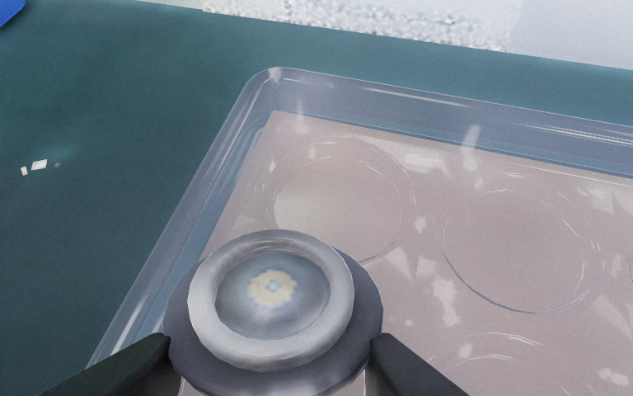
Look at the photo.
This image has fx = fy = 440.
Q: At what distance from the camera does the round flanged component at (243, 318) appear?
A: ~0.075 m
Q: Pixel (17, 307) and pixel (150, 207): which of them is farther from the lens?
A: pixel (150, 207)
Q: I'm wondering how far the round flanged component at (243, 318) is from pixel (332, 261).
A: ~0.019 m
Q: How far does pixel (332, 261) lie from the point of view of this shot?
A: ~0.082 m
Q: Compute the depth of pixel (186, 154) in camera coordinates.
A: ~0.171 m
